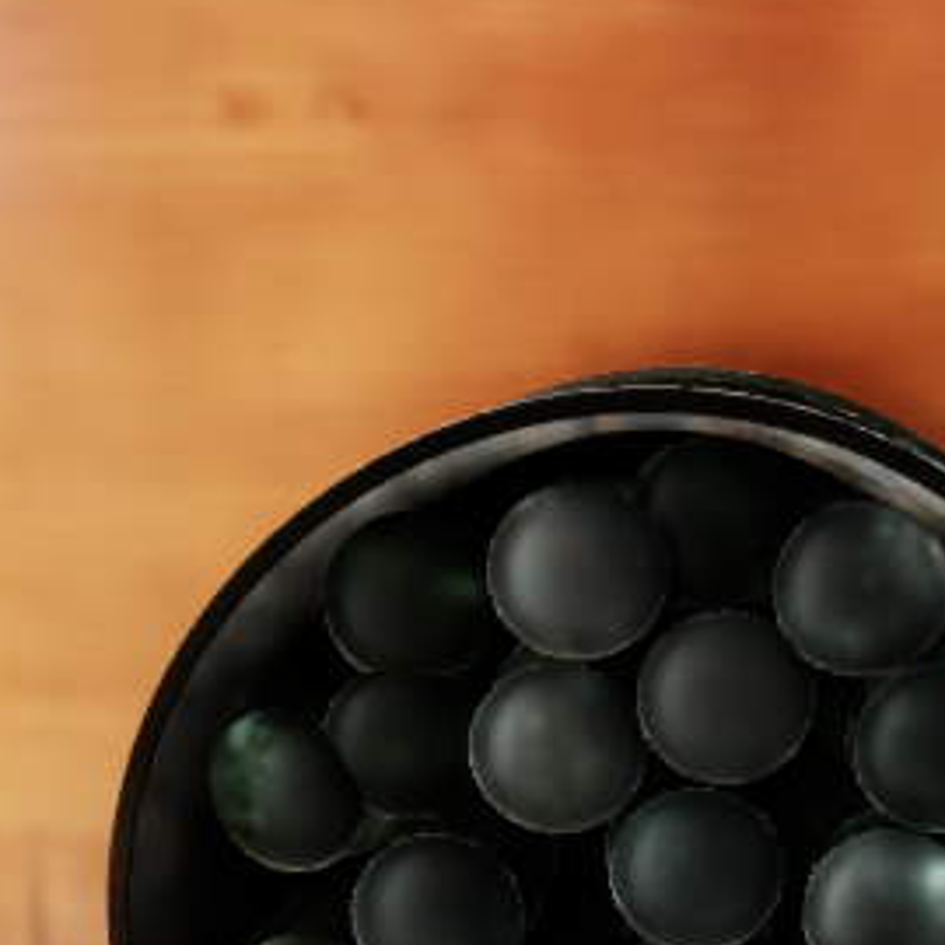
How wide is the black go stone at <701, 719>, for grasping purposes?
Answer:
2 centimetres.
What's the depth to the black go stone at <701, 719>?
Answer:
19 centimetres.
